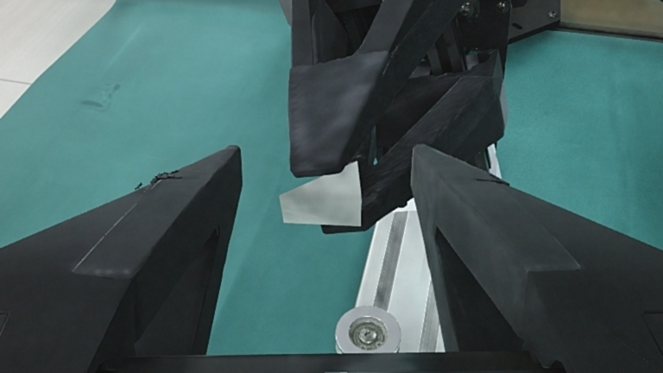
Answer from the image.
Q1. Give me the range from the camera to the white trapezoid near <312, 199>. Roughly is fine. Write numbers in words.
A1. Sixteen centimetres

Q2. Tell me how far into the scene pixel <179, 145> sits, measured from the camera. Roughly is fine. Write numbers in words.
A2. Fifty-three centimetres

Q3. Depth of pixel <149, 28> from the viewer? Roughly is fine. Write numbers in words.
A3. Sixty-five centimetres

Q4. Could you check which is nearer to the camera, pixel <167, 311> or pixel <14, 123>?
A4. Pixel <167, 311>

Q5. the depth at pixel <369, 66>? Roughly is fine. Write numbers in words.
A5. Seventeen centimetres

Q6. What depth would a depth sensor at the camera report for pixel <49, 57>? Roughly is fine. Write numbers in words.
A6. One hundred ninety-one centimetres

